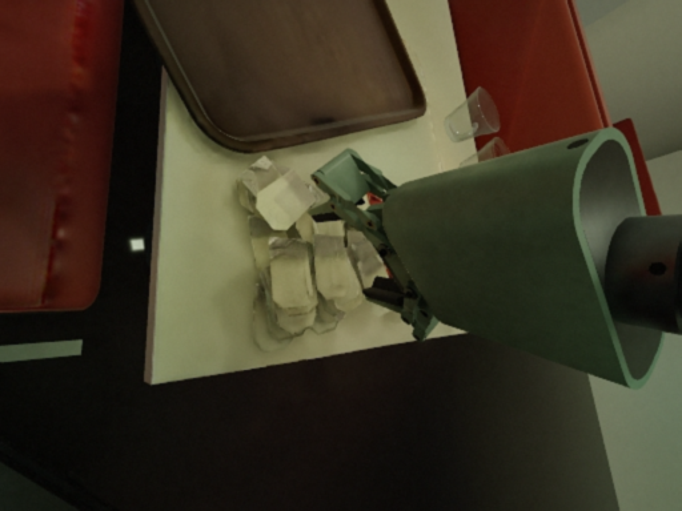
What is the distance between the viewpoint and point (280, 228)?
27.0 centimetres

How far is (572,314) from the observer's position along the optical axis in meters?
0.109

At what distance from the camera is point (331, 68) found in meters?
0.410

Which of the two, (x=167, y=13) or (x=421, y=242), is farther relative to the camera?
(x=167, y=13)

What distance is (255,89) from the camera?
0.323 metres

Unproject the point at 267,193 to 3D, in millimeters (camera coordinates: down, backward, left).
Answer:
(-54, -268, 64)

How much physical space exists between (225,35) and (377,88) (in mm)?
237

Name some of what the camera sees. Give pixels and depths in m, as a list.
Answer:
- white tea bag (284, 201): 0.278 m

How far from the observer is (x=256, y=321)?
270 millimetres

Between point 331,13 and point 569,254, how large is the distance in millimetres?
491

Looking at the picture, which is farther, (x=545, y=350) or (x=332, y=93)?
(x=332, y=93)

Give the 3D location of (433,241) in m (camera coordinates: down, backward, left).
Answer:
(-0.006, -0.140, -0.042)

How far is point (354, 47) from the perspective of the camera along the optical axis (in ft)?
1.499

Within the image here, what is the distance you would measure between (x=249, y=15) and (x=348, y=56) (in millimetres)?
152

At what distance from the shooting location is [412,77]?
0.523m

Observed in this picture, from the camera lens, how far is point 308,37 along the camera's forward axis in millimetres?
394

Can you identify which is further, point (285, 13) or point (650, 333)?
point (285, 13)

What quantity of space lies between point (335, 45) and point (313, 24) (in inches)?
1.46
